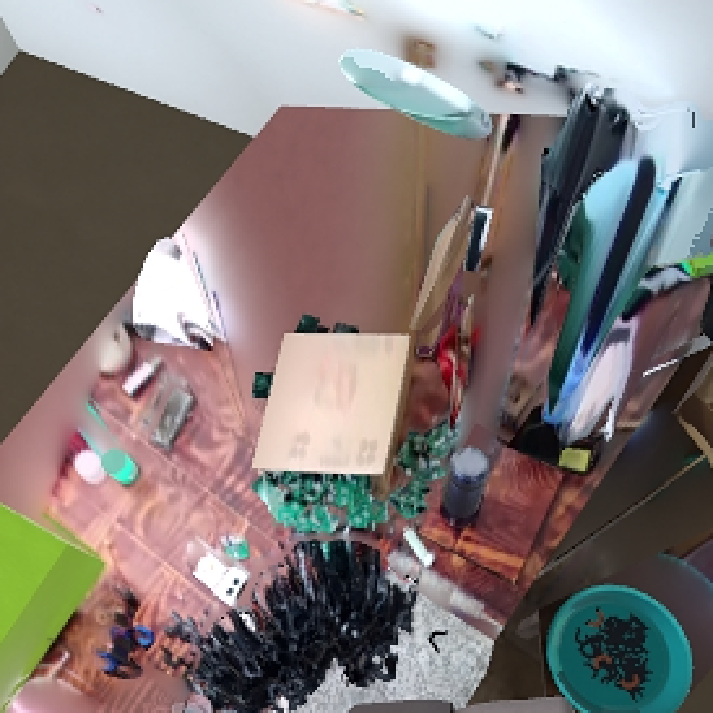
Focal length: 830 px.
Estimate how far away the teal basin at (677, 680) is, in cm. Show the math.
Physical span ≈ 30.5 cm
Edges: (547, 657), (692, 657)
Apparent span = 692 − 547 = 145 px
Depth = focal length × physical span ÷ apparent span = 830 × 30.5 ÷ 145 = 174.6 cm
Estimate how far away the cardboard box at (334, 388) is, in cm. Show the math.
Physical span ≈ 30.8 cm
Edges: (319, 473), (344, 333)
Apparent span = √((344 − 319)² + (473 − 333)²) = 142 px
Depth = focal length × physical span ÷ apparent span = 830 × 30.8 ÷ 142 = 180.0 cm
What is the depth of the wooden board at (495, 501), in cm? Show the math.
Physical span ≈ 27.0 cm
Edges: (465, 559), (521, 452)
Apparent span = √((521 − 465)² + (559 − 452)²) = 121 px
Depth = focal length × physical span ÷ apparent span = 830 × 27.0 ÷ 121 = 185.2 cm
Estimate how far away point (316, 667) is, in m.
1.73
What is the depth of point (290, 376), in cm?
177.0
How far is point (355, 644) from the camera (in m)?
1.73
